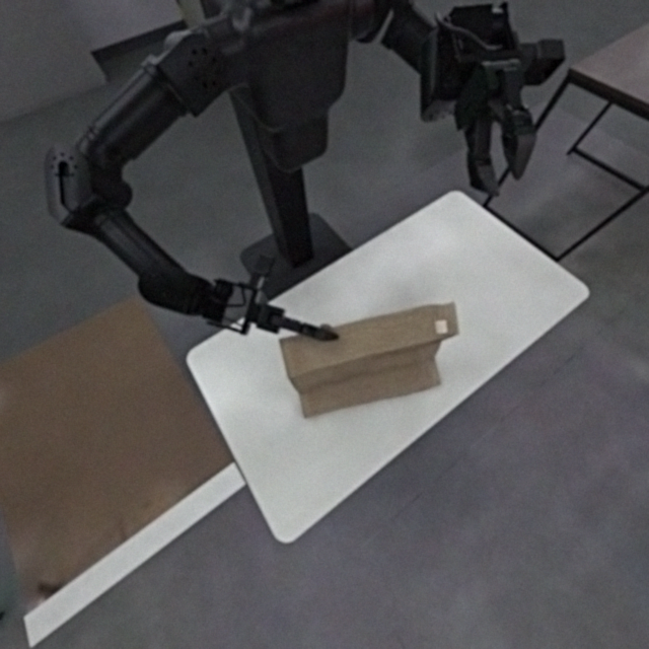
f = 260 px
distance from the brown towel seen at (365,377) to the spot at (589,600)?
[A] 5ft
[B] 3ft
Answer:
A
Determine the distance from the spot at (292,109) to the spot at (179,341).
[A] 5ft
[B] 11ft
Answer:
A
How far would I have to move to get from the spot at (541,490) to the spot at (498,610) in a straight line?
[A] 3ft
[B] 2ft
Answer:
B
